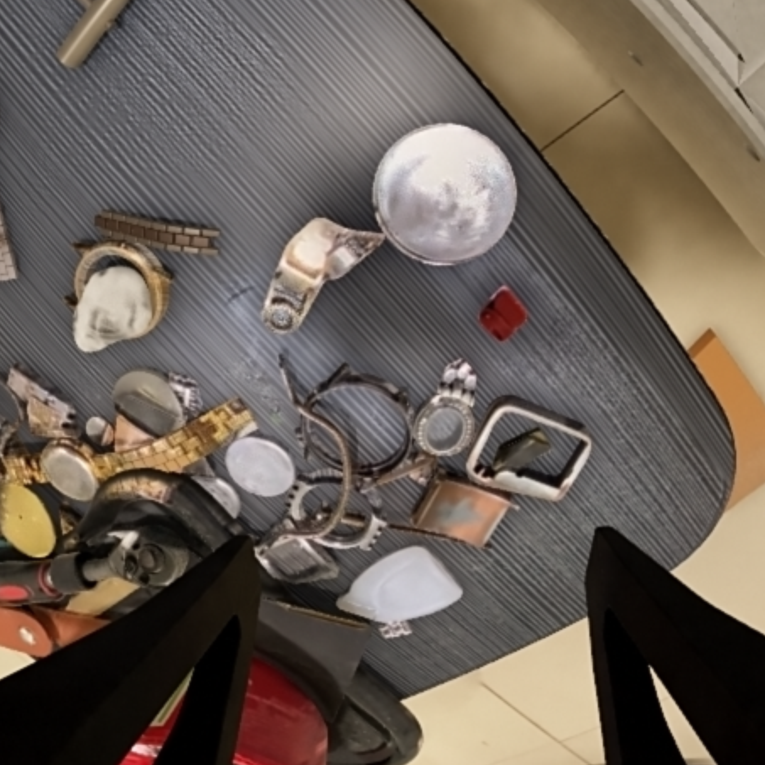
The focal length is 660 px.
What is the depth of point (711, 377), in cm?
48.8
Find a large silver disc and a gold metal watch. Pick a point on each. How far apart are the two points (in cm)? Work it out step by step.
Large silver disc: at (446, 213), depth ~ 20.5 cm
Gold metal watch: at (217, 431), depth ~ 25.0 cm
Offset in the image plane ~ 11.5 cm
Depth offset = 25.0 - 20.5 = 4.5 cm
Distance = sqrt(offset in the image plane**2 + depth offset**2) = sqrt(11.5**2 + 4.5**2) = 12.3 cm
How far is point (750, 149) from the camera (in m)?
0.22
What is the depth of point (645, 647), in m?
0.08
